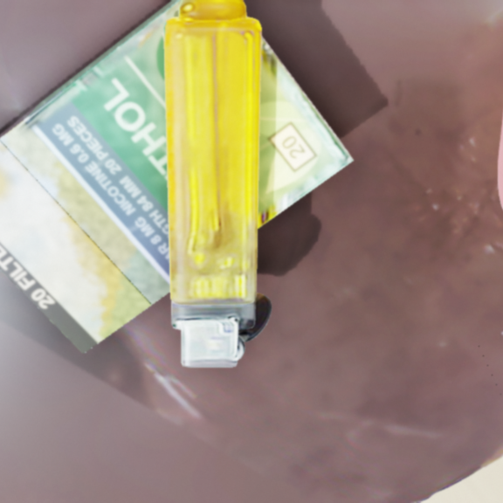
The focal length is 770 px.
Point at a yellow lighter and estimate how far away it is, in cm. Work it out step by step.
Position in the image: (206, 100)
Opposite edges: (167, 185), (258, 182)
Apparent size = √((258 − 167)² + (185 − 182)²) = 91 px
Real size ≈ 2.3 cm
Distance from the camera = focal length × real size ÷ apparent size = 770 × 2.3 ÷ 91 = 19.5 cm
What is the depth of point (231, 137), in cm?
19.2
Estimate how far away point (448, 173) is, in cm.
23.3
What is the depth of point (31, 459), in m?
0.266
